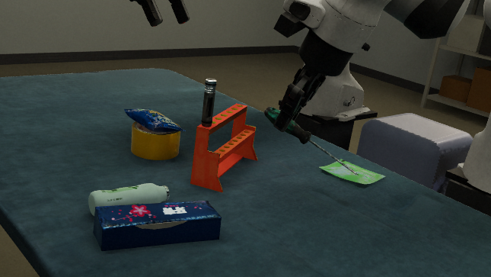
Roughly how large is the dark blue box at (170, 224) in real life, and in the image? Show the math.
Actual span ~ 16.8 cm
Opposite edges: (93, 229), (220, 221)
Span in pixels = sqrt((220 - 93)**2 + (229 - 221)**2) = 127 px
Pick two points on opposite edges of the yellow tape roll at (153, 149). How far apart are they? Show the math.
Actual span ~ 8.7 cm
Opposite edges: (131, 138), (178, 148)
Span in pixels = sqrt((178 - 131)**2 + (148 - 138)**2) = 48 px
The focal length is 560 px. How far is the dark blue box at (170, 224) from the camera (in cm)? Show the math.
Distance = focal length * actual span / span in pixels = 560 * 16.8 / 127 = 74.1 cm
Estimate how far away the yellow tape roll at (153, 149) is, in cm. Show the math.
Distance = focal length * actual span / span in pixels = 560 * 8.7 / 48 = 101.5 cm
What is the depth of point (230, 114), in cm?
98.2
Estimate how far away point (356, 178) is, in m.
1.04
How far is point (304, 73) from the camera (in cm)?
83.8
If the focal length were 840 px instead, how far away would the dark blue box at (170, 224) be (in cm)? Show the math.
Distance = focal length * actual span / span in pixels = 840 * 16.8 / 127 = 111.1 cm
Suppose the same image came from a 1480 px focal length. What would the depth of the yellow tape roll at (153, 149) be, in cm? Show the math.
Distance = focal length * actual span / span in pixels = 1480 * 8.7 / 48 = 268.2 cm
